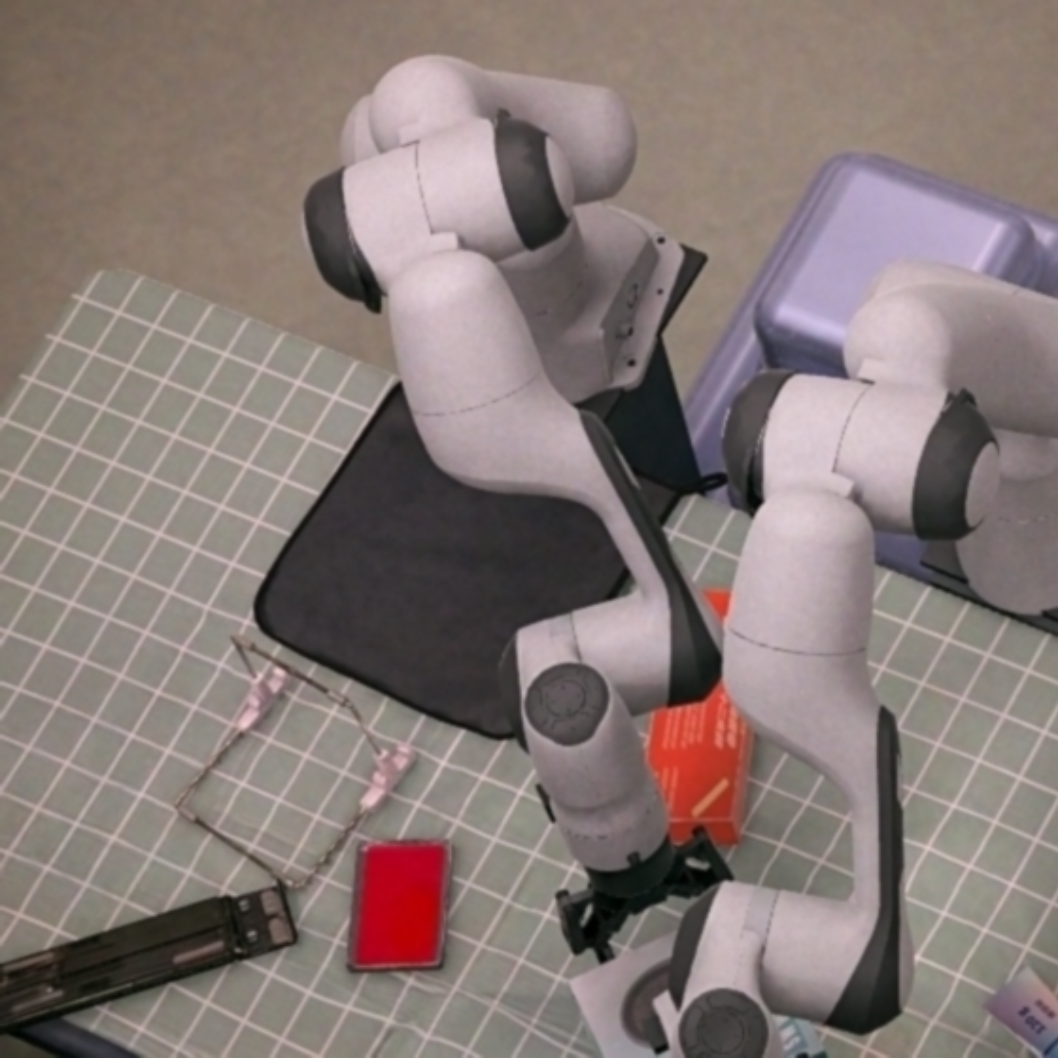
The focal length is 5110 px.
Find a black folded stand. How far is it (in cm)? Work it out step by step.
Position in the image: (163, 945)
Edges: (130, 922), (151, 989)
Apparent size = √((151 − 130)² + (989 − 922)²) = 70 px
Real size ≈ 6.3 cm
Depth = focal length × real size ÷ apparent size = 5110 × 6.3 ÷ 70 = 459.9 cm
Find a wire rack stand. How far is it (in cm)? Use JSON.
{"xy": [384, 775], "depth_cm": 447.9}
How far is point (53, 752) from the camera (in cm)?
455.9
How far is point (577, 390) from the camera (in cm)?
464.6
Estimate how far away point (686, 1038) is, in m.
3.884
